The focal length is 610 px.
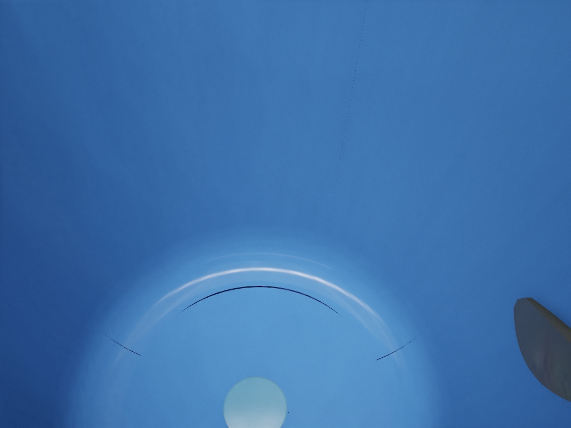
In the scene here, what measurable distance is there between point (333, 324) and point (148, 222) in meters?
0.034

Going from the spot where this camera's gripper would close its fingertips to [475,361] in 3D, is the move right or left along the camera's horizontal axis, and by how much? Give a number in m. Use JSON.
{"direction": "right", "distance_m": 0.029}

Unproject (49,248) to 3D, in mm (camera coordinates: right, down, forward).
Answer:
(-31, 5, 80)

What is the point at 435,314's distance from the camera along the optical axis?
3.41 inches

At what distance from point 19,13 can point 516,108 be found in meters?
0.053

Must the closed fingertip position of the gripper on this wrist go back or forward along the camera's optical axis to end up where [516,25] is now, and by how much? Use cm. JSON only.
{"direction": "back", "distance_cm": 1.9}

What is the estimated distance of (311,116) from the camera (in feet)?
0.271

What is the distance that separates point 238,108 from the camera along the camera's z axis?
0.083 m

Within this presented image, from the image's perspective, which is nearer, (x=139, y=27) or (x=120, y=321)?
(x=139, y=27)

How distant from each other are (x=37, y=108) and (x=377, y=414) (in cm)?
6.3

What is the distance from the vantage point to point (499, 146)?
67 mm

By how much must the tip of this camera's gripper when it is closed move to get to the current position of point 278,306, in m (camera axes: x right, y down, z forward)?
(0.004, -0.003, 0.022)

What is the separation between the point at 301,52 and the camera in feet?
0.249

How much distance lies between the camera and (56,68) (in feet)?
0.227

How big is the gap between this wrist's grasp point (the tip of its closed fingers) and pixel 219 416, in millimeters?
17

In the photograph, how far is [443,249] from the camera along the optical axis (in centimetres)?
8.1

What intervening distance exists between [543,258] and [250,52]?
0.139 ft

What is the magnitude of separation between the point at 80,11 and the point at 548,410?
0.065m

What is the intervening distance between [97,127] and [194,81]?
0.045 ft

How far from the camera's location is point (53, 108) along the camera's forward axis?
7.2cm

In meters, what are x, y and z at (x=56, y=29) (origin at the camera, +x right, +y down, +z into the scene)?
(-0.025, -0.020, 0.067)

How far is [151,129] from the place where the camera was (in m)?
0.082

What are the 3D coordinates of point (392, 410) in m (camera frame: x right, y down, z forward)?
(0.016, 0.029, 0.090)

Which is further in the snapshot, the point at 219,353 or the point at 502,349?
the point at 219,353
